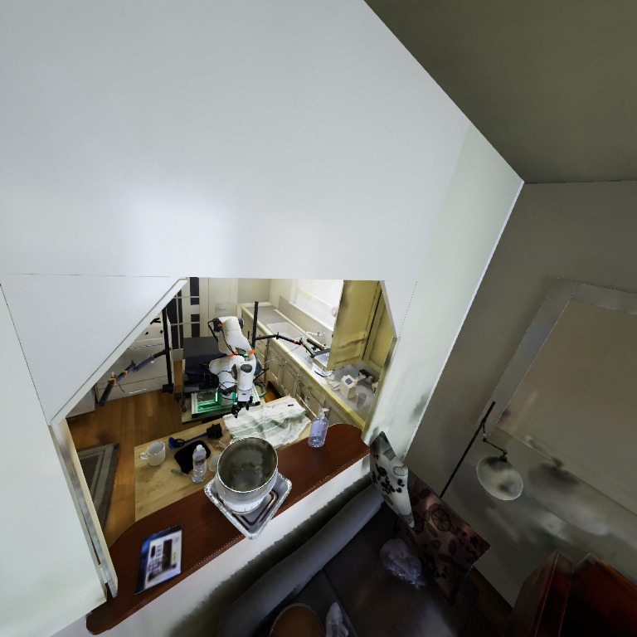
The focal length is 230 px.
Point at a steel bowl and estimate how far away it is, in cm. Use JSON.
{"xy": [247, 455], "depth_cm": 111.9}
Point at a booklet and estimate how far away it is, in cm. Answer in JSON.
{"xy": [156, 553], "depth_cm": 84.6}
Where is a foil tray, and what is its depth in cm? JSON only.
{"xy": [281, 485], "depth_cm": 110.6}
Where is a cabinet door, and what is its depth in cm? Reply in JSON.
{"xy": [363, 293], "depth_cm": 176.7}
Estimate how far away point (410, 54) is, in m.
0.62
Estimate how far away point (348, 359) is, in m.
1.99
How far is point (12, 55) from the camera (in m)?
0.29
